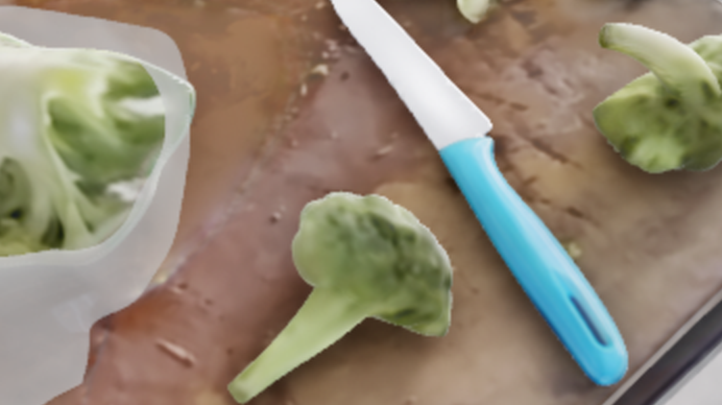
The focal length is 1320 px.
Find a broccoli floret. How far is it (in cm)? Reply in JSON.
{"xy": [656, 111], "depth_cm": 42.9}
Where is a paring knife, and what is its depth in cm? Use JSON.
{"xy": [556, 289], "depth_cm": 42.3}
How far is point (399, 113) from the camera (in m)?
0.466
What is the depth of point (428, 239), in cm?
40.6
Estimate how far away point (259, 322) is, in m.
0.434
